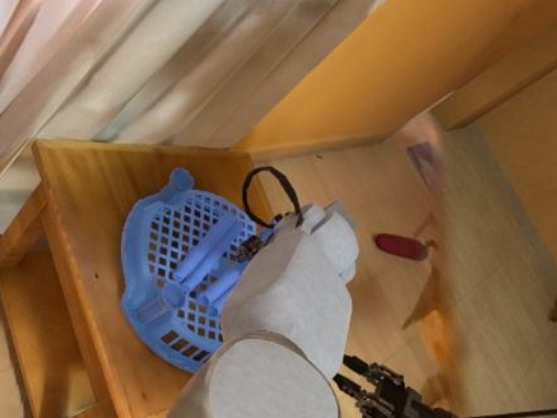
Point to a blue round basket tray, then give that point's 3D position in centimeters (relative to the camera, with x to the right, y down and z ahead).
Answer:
[147, 301], at (-20.1, 14.3, 81.7)

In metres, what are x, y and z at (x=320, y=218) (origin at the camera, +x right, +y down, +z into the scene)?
(0.044, 0.013, 0.609)

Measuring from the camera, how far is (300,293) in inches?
17.08

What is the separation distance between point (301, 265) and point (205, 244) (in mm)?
436

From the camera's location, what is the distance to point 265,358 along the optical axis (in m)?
0.309

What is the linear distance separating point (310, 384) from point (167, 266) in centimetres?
55.7

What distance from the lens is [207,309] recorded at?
2.776ft

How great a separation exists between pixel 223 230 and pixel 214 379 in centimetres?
65.5

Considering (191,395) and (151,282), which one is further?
(151,282)

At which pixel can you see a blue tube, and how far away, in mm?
(233, 233), 938 mm

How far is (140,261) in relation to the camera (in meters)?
0.808

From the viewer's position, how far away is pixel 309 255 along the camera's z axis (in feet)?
1.627

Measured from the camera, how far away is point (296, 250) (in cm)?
48.8

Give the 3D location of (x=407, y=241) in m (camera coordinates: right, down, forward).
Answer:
(0.552, 0.151, 2.443)

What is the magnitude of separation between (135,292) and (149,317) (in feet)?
0.150

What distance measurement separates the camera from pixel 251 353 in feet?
1.010

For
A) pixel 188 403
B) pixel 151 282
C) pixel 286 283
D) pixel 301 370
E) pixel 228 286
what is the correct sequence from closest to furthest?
pixel 188 403 < pixel 301 370 < pixel 286 283 < pixel 151 282 < pixel 228 286

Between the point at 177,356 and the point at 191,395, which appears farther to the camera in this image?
the point at 177,356

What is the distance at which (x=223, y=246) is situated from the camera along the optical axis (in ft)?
2.975
